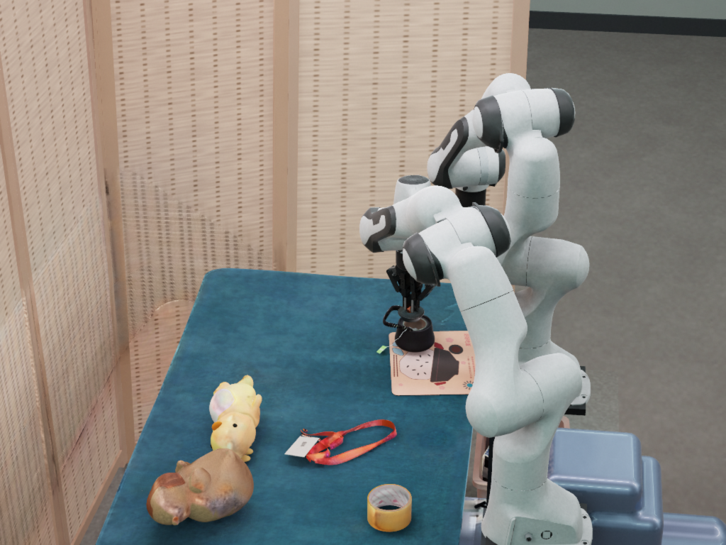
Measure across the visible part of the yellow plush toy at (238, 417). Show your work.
Actual size ≈ 10.9 cm
Opposite edges: (210, 414), (259, 420)
Apparent size = √((259 − 210)² + (420 − 414)²) = 49 px
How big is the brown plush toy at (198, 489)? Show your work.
Actual size ≈ 22.0 cm
Opposite edges: (146, 506), (250, 473)
Apparent size = √((250 − 146)² + (506 − 473)²) = 109 px
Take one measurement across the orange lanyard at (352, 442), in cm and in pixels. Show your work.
Actual size ≈ 24.7 cm
Opposite edges: (286, 451), (395, 437)
Apparent size = √((395 − 286)² + (451 − 437)²) = 110 px
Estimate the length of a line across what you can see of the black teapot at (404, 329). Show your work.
Actual size ≈ 13.3 cm
Opposite edges: (382, 321), (434, 340)
Apparent size = √((434 − 382)² + (340 − 321)²) = 55 px
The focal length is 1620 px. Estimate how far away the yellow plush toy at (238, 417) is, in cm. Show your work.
Distance from the camera = focal length × actual size / apparent size = 1620 × 10.9 / 49 = 360.4 cm
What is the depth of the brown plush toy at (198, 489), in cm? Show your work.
Distance from the camera = focal length × actual size / apparent size = 1620 × 22.0 / 109 = 327.0 cm
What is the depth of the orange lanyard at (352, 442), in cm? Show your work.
Distance from the camera = focal length × actual size / apparent size = 1620 × 24.7 / 110 = 363.8 cm
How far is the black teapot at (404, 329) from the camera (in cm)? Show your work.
Distance from the camera = focal length × actual size / apparent size = 1620 × 13.3 / 55 = 391.7 cm
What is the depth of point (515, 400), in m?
3.043
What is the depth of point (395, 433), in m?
3.569
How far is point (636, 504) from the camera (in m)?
3.399
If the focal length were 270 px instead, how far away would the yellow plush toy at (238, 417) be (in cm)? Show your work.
Distance from the camera = focal length × actual size / apparent size = 270 × 10.9 / 49 = 60.1 cm
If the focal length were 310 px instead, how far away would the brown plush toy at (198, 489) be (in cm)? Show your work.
Distance from the camera = focal length × actual size / apparent size = 310 × 22.0 / 109 = 62.6 cm
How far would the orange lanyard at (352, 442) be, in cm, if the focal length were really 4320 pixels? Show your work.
Distance from the camera = focal length × actual size / apparent size = 4320 × 24.7 / 110 = 970.0 cm
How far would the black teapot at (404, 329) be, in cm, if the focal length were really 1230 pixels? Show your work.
Distance from the camera = focal length × actual size / apparent size = 1230 × 13.3 / 55 = 297.4 cm
